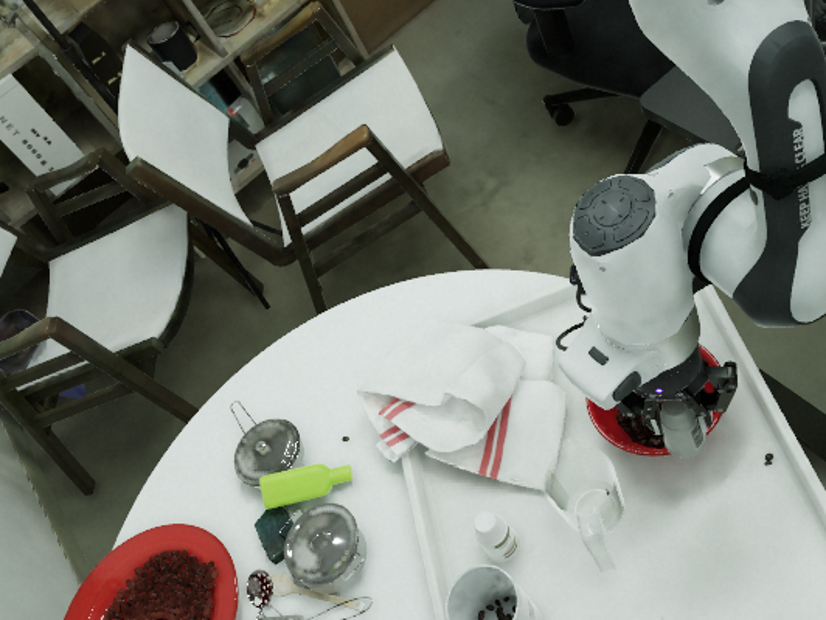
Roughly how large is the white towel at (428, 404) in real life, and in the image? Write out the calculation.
True size: about 21.3 cm
Edges: (383, 456), (489, 334)
Apparent size = sqrt((489 - 383)^2 + (456 - 334)^2) = 162 px
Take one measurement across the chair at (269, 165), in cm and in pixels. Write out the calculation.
True size: about 64.5 cm
Edges: (158, 194), (436, 122)
Apparent size = sqrt((436 - 158)^2 + (194 - 122)^2) = 287 px
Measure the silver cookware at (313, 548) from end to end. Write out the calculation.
True size: about 10.0 cm
Edges: (290, 572), (350, 512)
Apparent size = sqrt((350 - 290)^2 + (572 - 512)^2) = 85 px
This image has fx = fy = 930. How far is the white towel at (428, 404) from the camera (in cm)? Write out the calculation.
Distance from the camera = focal length * true size / apparent size = 930 * 21.3 / 162 = 122.3 cm
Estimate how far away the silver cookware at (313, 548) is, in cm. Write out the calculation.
Distance from the camera = focal length * true size / apparent size = 930 * 10.0 / 85 = 109.4 cm
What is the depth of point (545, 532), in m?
1.089
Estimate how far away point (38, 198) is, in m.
2.242
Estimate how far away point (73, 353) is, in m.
1.879
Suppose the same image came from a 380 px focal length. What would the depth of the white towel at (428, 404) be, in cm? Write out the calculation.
Distance from the camera = focal length * true size / apparent size = 380 * 21.3 / 162 = 50.0 cm
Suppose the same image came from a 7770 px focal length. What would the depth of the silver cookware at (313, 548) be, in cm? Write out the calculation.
Distance from the camera = focal length * true size / apparent size = 7770 * 10.0 / 85 = 914.1 cm
